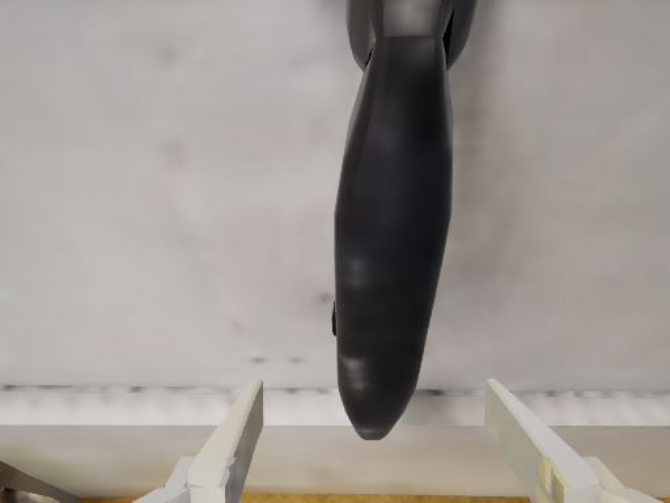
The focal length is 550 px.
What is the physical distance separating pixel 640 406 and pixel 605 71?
0.264 m

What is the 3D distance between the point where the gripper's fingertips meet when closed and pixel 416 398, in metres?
0.154

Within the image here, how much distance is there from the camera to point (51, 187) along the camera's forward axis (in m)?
0.197

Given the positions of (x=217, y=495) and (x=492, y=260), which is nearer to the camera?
(x=217, y=495)

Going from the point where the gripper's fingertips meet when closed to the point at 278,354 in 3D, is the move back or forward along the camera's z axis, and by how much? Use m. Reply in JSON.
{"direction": "forward", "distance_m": 0.106}

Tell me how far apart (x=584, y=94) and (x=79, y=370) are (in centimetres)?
30.0

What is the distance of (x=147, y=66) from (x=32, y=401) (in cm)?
26.8

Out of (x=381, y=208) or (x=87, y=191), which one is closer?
(x=381, y=208)

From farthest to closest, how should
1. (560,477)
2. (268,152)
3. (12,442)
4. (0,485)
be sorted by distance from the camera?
(0,485) > (12,442) > (268,152) > (560,477)

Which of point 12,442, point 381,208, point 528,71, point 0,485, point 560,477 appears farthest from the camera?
point 0,485

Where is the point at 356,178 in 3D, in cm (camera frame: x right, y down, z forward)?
(0.4, -1.4, 10.6)

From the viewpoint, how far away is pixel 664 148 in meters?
0.180

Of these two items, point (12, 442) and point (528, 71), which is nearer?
point (528, 71)

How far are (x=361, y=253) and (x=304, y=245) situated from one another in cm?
10.1

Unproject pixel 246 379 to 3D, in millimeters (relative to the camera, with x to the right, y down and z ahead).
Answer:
(-54, 78, 333)

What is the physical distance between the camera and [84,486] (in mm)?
489

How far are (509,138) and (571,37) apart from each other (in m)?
0.037

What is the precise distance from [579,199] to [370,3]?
0.137 metres

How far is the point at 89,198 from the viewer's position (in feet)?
0.660

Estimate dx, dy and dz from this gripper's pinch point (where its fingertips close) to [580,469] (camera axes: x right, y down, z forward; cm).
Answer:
(4.7, 0.0, -6.3)

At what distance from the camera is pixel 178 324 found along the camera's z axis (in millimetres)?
278

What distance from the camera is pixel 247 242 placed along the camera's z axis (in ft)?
0.730

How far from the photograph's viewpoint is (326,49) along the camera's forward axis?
15.1 cm

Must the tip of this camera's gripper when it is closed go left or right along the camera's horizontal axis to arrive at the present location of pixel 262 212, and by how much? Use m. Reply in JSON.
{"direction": "left", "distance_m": 0.042}

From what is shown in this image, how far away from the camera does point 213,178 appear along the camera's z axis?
0.632 ft

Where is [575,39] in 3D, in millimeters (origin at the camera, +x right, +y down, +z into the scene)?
(65, -57, 149)

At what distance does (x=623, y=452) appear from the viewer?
1.279 ft
